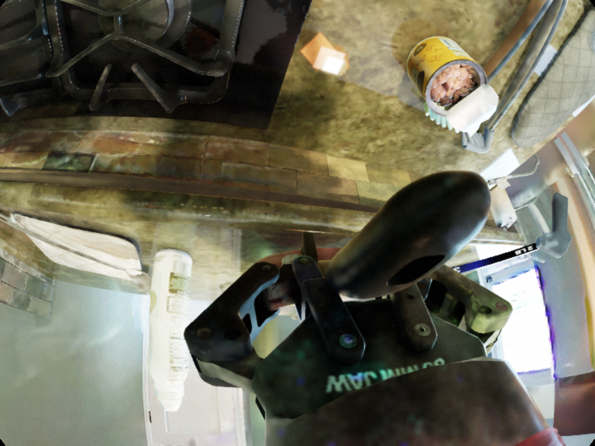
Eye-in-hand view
### What's the range from the camera to the grey oven mitt at (553, 99)? Measure in cm. Just the number.
22.0

### How far back from the lens is the light quilted pot holder at (126, 252)? Measure in cm. Just the number.
27.3

### The spray bottle at (166, 340) is how far from the camera? Measure in cm. Just the number.
24.0

